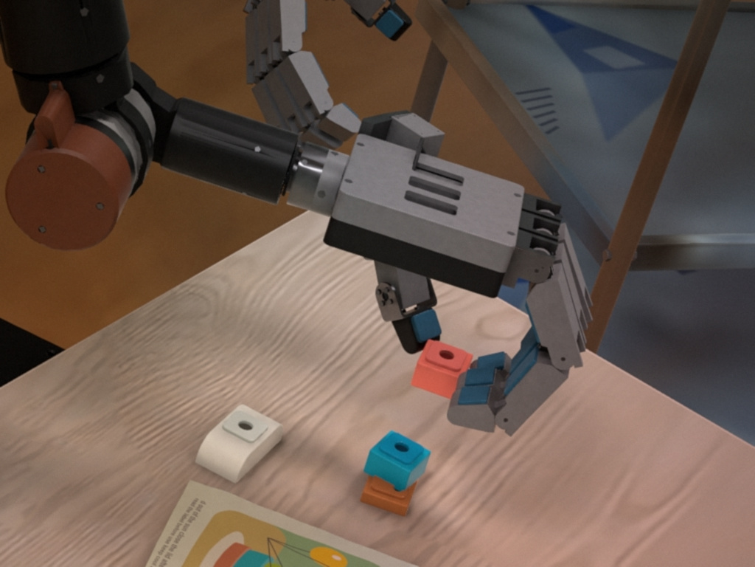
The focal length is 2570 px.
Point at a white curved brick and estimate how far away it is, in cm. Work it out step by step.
Position in the image: (251, 444)
Endpoints: (219, 423), (257, 462)
Span in the image = √((257 - 219)² + (462 - 423)²) = 54 px
Actual span ≈ 3.6 cm
Depth = focal length · actual span / span in the image = 2570 · 3.6 / 54 = 171.3 cm
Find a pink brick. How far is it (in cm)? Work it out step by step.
Position in the image: (433, 368)
Endpoints: (433, 392), (450, 345)
Span in the image = √((450 - 433)² + (392 - 345)²) = 50 px
Actual span ≈ 3.4 cm
Depth = focal length · actual span / span in the image = 2570 · 3.4 / 50 = 174.8 cm
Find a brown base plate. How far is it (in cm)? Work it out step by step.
Position in the image: (401, 500)
Endpoints: (365, 482), (411, 497)
Span in the image = √((411 - 365)² + (497 - 482)²) = 48 px
Actual span ≈ 3.2 cm
Depth = focal length · actual span / span in the image = 2570 · 3.2 / 48 = 171.3 cm
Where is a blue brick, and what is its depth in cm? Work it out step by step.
Position in the image: (388, 460)
Endpoints: (386, 481), (409, 438)
Span in the image = √((409 - 386)² + (481 - 438)²) = 49 px
Actual span ≈ 3.4 cm
Depth = focal length · actual span / span in the image = 2570 · 3.4 / 49 = 178.3 cm
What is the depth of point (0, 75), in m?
3.529
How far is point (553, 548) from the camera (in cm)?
172.1
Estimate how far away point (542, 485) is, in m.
1.777
